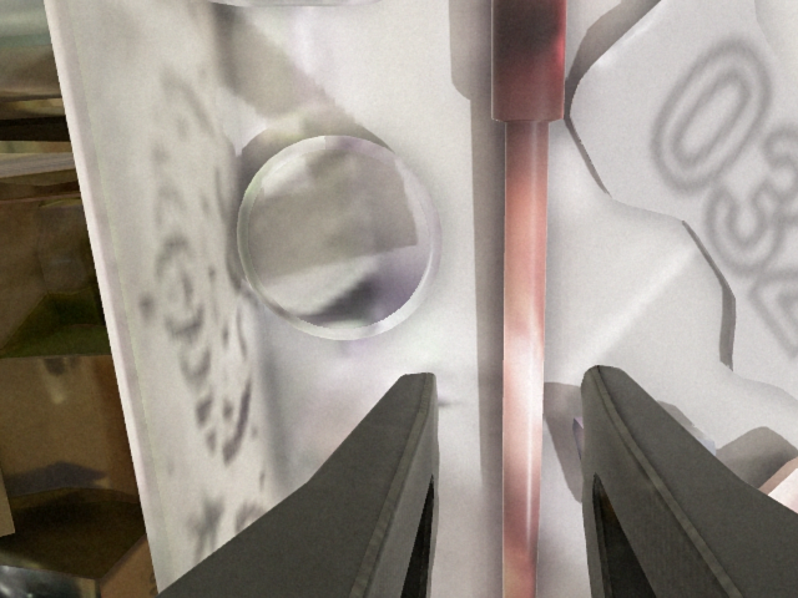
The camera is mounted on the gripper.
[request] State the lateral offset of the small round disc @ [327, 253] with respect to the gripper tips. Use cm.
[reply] Left by 3.3 centimeters.
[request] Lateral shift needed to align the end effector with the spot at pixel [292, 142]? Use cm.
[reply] Left by 4.0 centimeters.
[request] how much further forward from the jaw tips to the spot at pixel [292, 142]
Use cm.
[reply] 5.3 centimeters.
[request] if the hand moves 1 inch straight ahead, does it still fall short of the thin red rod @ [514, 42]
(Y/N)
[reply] Y.
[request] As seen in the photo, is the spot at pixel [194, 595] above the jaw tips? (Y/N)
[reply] N.
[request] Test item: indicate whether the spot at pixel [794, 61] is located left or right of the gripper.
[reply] Right.
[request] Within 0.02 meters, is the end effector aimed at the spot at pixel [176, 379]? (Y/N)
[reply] N.
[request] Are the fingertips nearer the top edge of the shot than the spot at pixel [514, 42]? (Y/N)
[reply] N.
